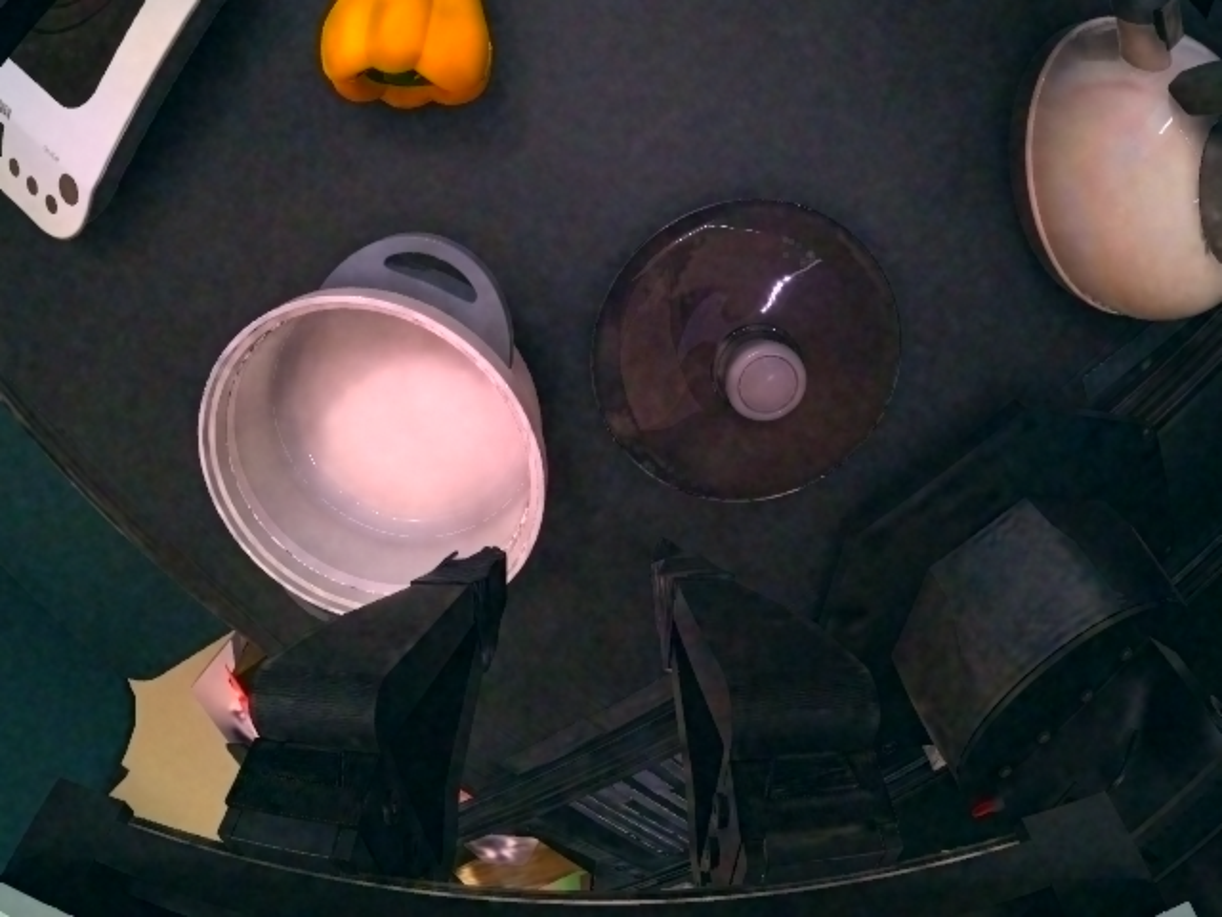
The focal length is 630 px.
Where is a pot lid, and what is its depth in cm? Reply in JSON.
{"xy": [718, 306], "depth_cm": 20.1}
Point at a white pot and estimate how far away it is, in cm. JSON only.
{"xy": [390, 455], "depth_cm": 23.7}
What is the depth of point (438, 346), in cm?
21.7
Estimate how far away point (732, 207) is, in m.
0.191
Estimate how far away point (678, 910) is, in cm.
5.5
